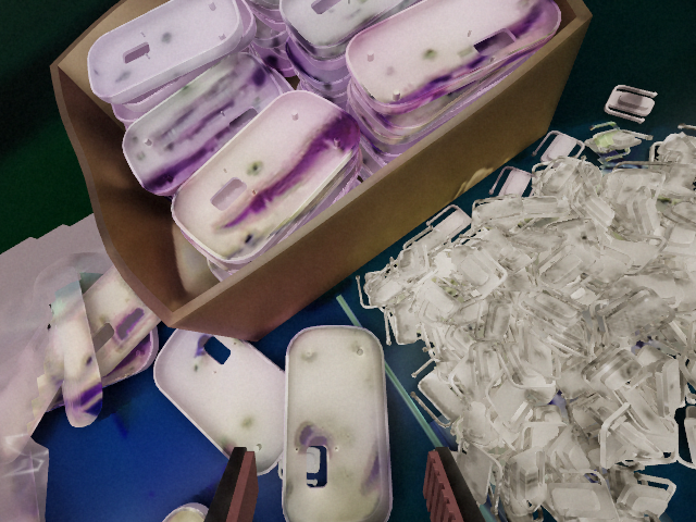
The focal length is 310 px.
Query: what is distance of the point at (474,76) to the camera
Tell me briefly.
Result: The camera is 132 mm from the point at (474,76).
Query: hey which is further back, the loose white clip @ (562,141) or the point at (446,474)
Tell me briefly.
Result: I'd go with the loose white clip @ (562,141).
Query: Find the distance between the loose plastic shell @ (345,414) and the camera. Tell me briefly.
Result: Somewhere near 147 mm.
